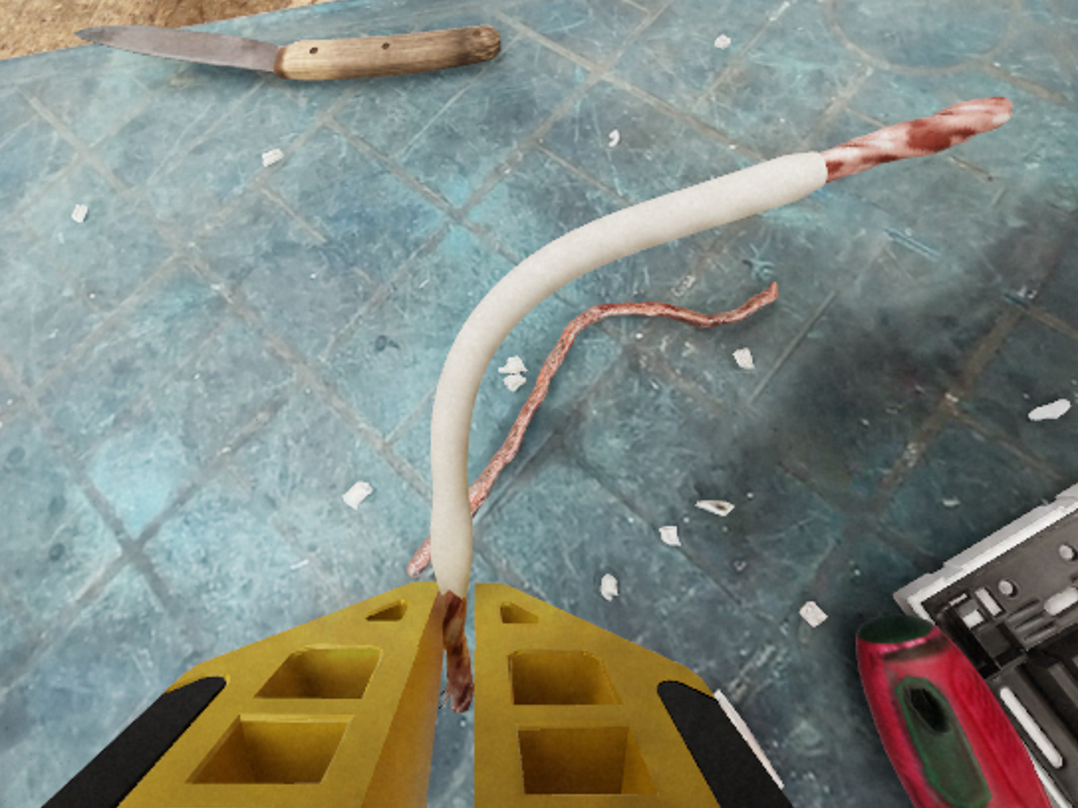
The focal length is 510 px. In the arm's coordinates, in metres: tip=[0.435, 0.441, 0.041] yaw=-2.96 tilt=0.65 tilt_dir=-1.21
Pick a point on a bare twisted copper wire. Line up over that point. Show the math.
Bare twisted copper wire: pixel (497, 463)
Where the gripper would land: (514, 554)
Gap right in the picture ≈ -0.005 m
Gap up in the picture ≈ 0.029 m
Picture right, in the arm's axes = (cos(yaw), sin(yaw)) = (cos(-2.96), sin(-2.96)) = (-0.984, -0.181)
Picture up, in the arm's axes = (-sin(yaw), cos(yaw)) = (0.181, -0.984)
Move = gap right * picture right + gap up * picture up = -0.005 * (-0.984, -0.181) + 0.029 * (0.181, -0.984) = (0.010, -0.028) m
Target = tip + move = (0.435, 0.441) + (0.010, -0.028) = (0.445, 0.413) m
Distance to move = sqrt(0.010^2 + (-0.028)^2) = 0.030 m
Lined up before the move (within 0.02 m)? 0.030 >= 0.02, so no
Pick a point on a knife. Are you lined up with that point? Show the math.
Knife: pixel (453, 44)
Where the gripper would land: (514, 554)
Gap right in the picture ≈ -0.025 m
Gap up in the picture ≈ 0.215 m
Picture right, in the arm's axes = (cos(yaw), sin(yaw)) = (cos(-2.96), sin(-2.96)) = (-0.984, -0.181)
Picture up, in the arm's axes = (-sin(yaw), cos(yaw)) = (0.181, -0.984)
Move = gap right * picture right + gap up * picture up = -0.025 * (-0.984, -0.181) + 0.215 * (0.181, -0.984) = (0.064, -0.207) m
Target = tip + move = (0.435, 0.441) + (0.064, -0.207) = (0.499, 0.234) m
Distance to move = sqrt(0.064^2 + (-0.207)^2) = 0.217 m
Lined up (within 0.02 m)? 0.217 >= 0.02, so no
